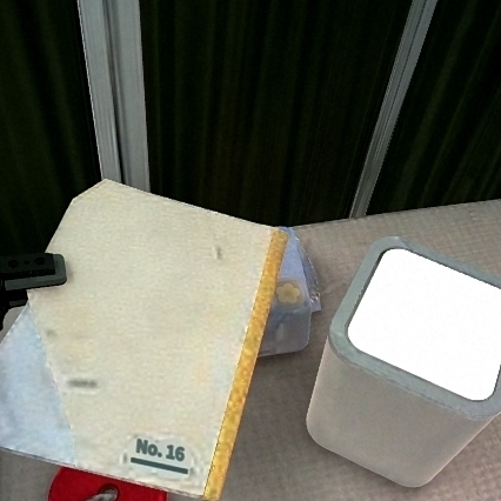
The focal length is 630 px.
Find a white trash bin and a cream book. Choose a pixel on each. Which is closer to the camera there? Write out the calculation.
White trash bin: at (406, 313), depth: about 49.8 cm
Cream book: at (188, 301), depth: about 42.0 cm
Depths: 42.0 < 49.8
Closer: cream book
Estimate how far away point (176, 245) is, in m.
0.450
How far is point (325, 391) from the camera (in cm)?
52.1
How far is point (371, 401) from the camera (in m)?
0.494
